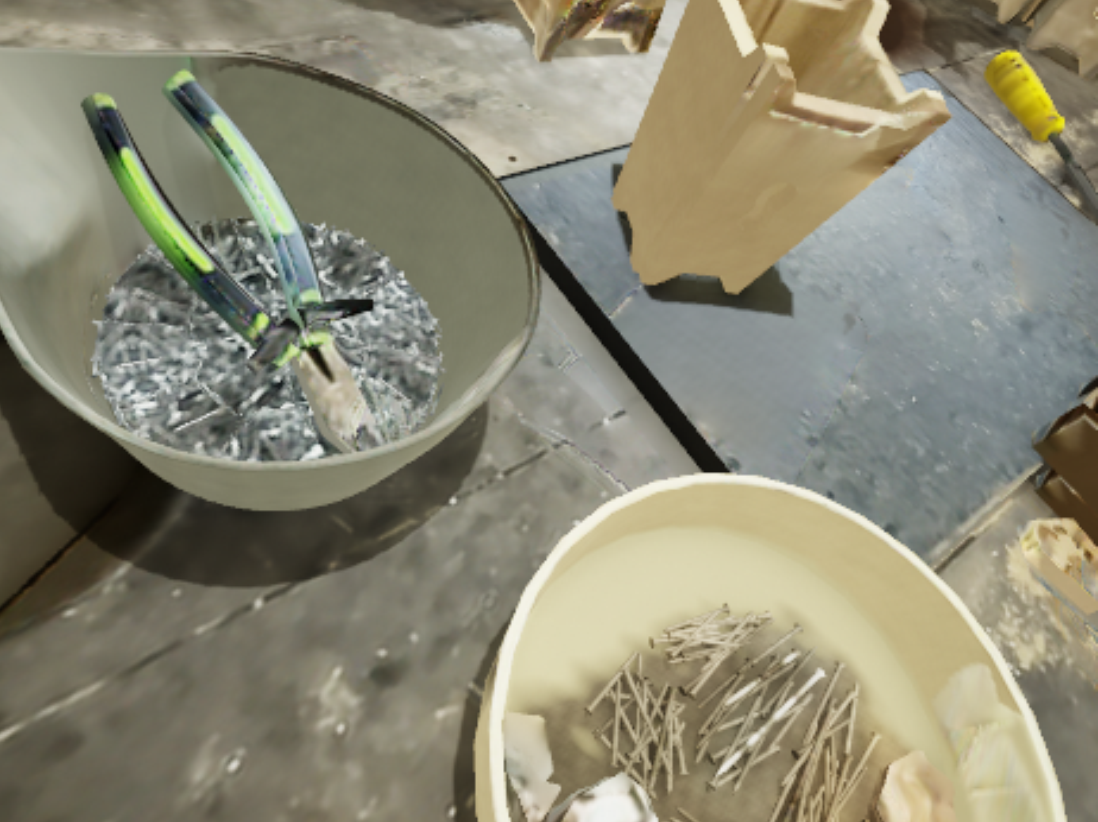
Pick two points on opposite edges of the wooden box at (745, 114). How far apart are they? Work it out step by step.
Physical size ≈ 13.8 cm
Opposite edges: (676, 31), (829, 216)
Size in the image = √((829 − 676)² + (216 − 31)²) = 240 px
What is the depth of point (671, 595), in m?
0.39
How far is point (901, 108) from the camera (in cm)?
40.9
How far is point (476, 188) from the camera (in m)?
0.40
